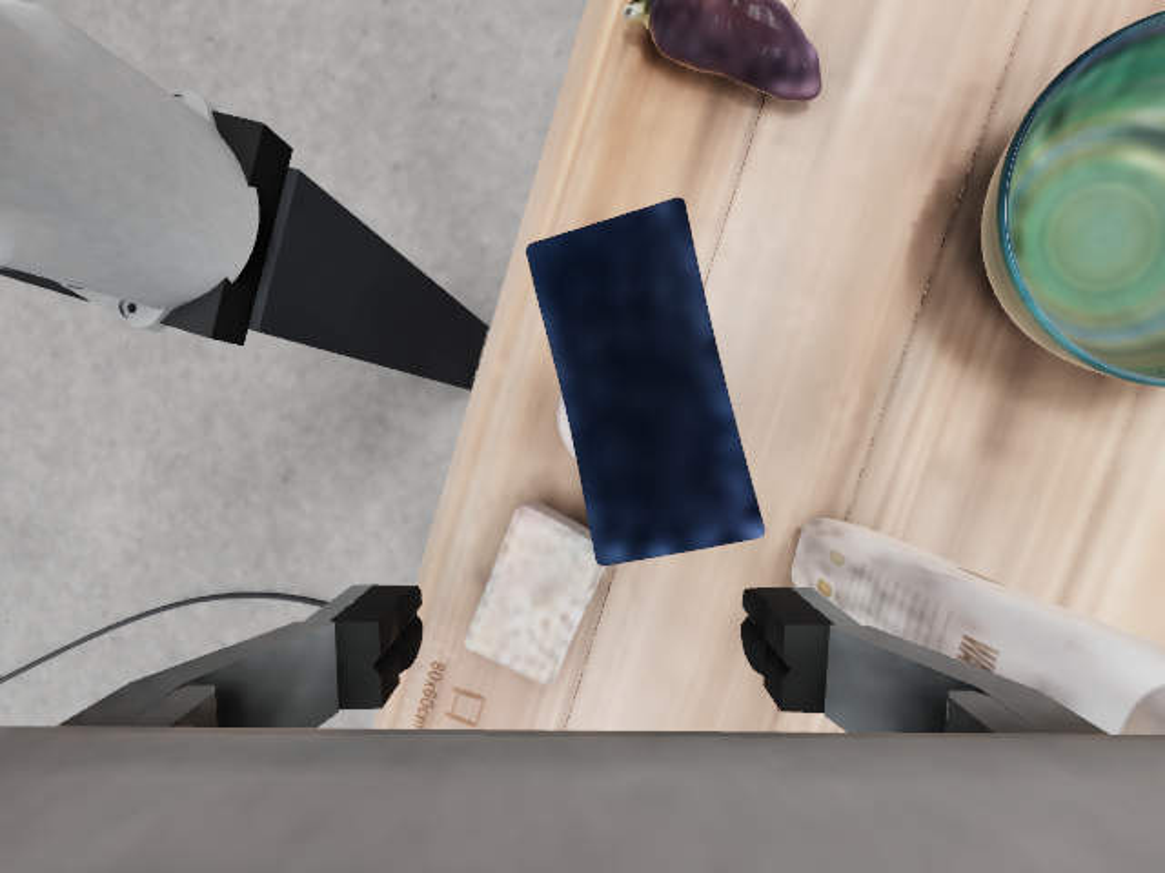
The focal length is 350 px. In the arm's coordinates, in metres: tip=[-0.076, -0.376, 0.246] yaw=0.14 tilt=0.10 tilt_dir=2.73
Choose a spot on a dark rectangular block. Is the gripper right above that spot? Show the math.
Dark rectangular block: pixel (632, 382)
Spot straight below the gripper: (603, 486)
Error right in the image ≈ 0.015 m
Error up in the image ≈ 0.062 m
Image right, in the arm's axes = (cos(yaw), sin(yaw)) = (cos(0.14), sin(0.14)) = (0.990, 0.140)
Image up, in the arm's axes = (-sin(yaw), cos(yaw)) = (-0.140, 0.990)
Move = error right × image right + error up × image up = 0.015 × (0.990, 0.140) + 0.062 × (-0.140, 0.990) = (0.006, 0.063) m
Goal = tip + move = (-0.076, -0.376) + (0.006, 0.063) = (-0.070, -0.313) m
Distance to move = √(0.006² + 0.063²) = 0.063 m
Lined up (within 0.02 m)? 0.063 ≥ 0.02, so no
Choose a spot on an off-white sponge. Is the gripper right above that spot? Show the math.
Off-white sponge: pixel (534, 612)
Spot straight below the gripper: (603, 486)
Error right in the image ≈ -0.049 m
Error up in the image ≈ -0.088 m
Image right, in the arm's axes = (cos(yaw), sin(yaw)) = (cos(0.14), sin(0.14)) = (0.990, 0.140)
Image up, in the arm's axes = (-sin(yaw), cos(yaw)) = (-0.140, 0.990)
Move = error right × image right + error up × image up = -0.049 × (0.990, 0.140) + (-0.088) × (-0.140, 0.990) = (-0.036, -0.094) m
Goal = tip + move = (-0.076, -0.376) + (-0.036, -0.094) = (-0.112, -0.470) m
Distance to move = √((-0.036)² + (-0.094)²) = 0.101 m
Lined up (within 0.02 m)? 0.101 ≥ 0.02, so no
